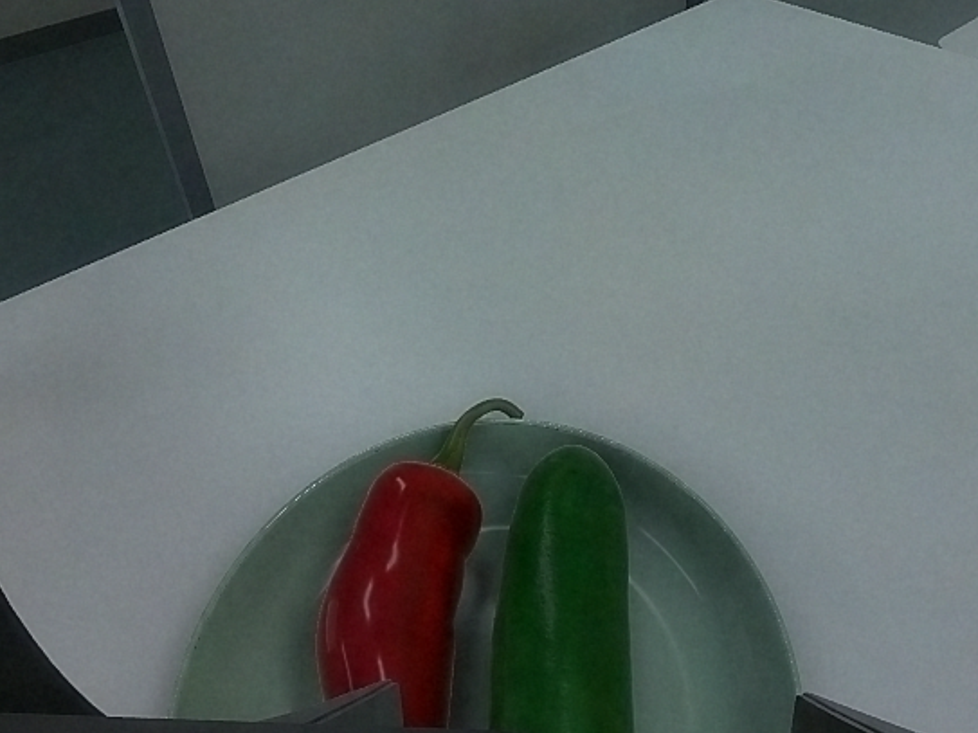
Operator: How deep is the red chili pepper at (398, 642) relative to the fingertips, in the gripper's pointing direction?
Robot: 68mm
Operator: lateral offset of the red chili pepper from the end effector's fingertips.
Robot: left: 56mm
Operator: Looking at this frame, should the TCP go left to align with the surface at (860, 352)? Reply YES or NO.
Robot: NO
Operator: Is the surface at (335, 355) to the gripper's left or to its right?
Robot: left
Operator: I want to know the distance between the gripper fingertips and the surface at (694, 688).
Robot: 137mm
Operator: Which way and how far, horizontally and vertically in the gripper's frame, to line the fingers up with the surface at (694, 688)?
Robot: right: 38mm, down: 97mm
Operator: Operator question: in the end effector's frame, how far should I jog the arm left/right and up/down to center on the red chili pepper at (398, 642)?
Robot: left: 56mm, down: 60mm
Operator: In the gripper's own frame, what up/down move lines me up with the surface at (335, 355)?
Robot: down: 53mm
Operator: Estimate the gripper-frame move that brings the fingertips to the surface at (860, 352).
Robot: right: 138mm, down: 45mm, forward: 246mm
